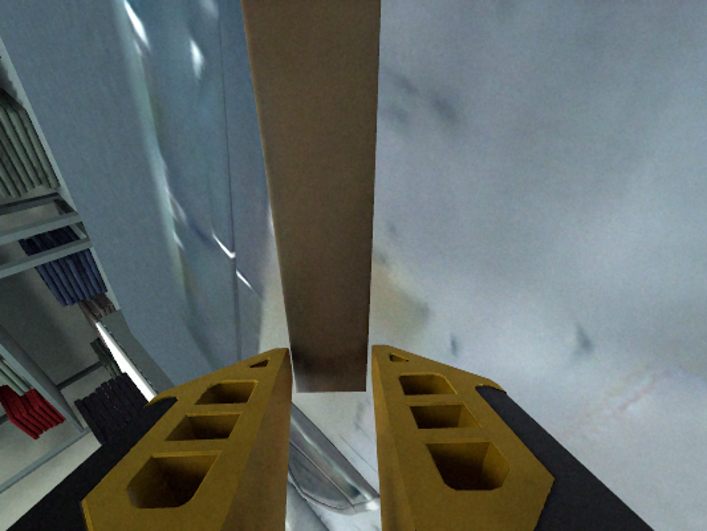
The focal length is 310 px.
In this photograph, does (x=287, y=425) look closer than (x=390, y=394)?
No

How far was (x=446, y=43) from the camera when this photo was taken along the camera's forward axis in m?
0.098

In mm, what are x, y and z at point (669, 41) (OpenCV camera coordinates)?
(71, -51, 73)

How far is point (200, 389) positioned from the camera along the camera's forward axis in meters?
0.067

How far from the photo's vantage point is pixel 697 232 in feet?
0.277

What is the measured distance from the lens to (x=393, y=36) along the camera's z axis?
105 millimetres

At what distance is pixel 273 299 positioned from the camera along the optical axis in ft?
0.778

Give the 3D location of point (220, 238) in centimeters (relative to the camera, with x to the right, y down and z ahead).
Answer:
(-11.4, -2.4, 25.9)

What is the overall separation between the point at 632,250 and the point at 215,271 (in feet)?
0.974

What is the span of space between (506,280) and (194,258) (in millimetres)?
297

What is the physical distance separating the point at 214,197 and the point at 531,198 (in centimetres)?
21.5

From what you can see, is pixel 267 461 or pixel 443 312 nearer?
pixel 267 461

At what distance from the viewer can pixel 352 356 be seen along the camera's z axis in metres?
0.095

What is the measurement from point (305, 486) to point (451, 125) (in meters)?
0.463

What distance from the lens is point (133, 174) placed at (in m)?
0.315

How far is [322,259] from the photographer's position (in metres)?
0.077

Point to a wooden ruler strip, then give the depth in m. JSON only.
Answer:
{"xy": [311, 65], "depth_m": 0.056}

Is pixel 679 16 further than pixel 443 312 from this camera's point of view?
No
